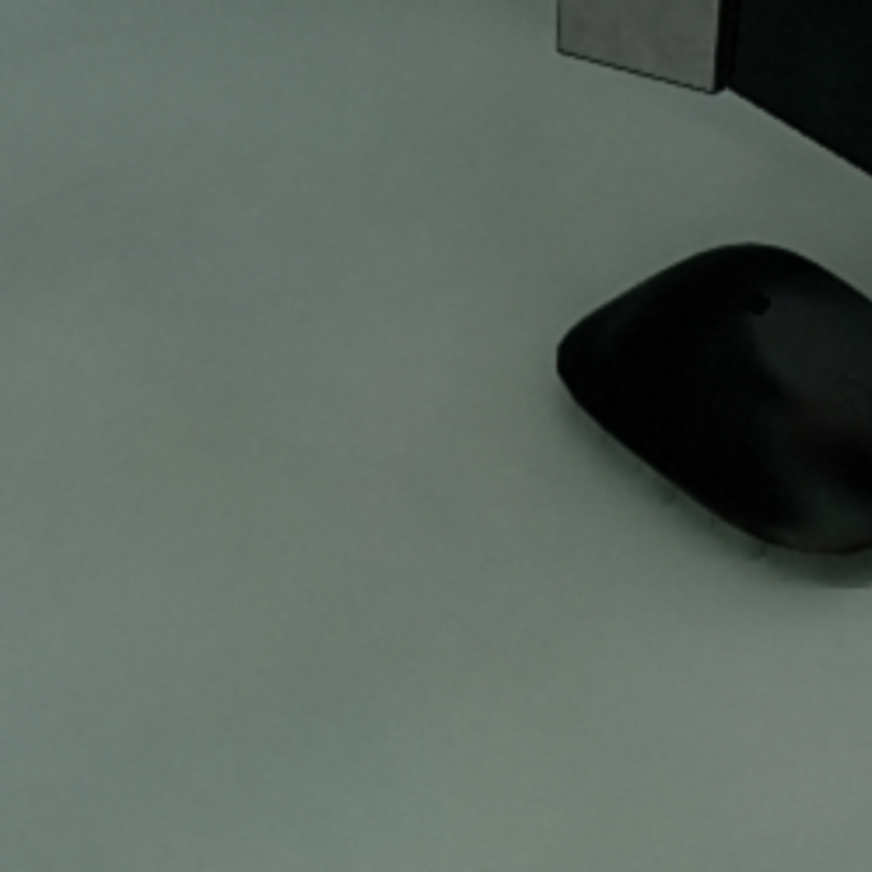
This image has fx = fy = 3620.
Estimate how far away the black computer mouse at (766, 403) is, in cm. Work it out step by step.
Actual span ~ 6.3 cm
Edge pixels: (690, 498), (856, 291)
Span in pixels = sqrt((856 - 690)**2 + (498 - 291)**2) = 265 px
Distance from the camera = focal length * actual span / span in pixels = 3620 * 6.3 / 265 = 86.1 cm
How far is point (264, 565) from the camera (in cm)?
84.7
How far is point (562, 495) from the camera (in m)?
0.854
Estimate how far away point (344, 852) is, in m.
0.776
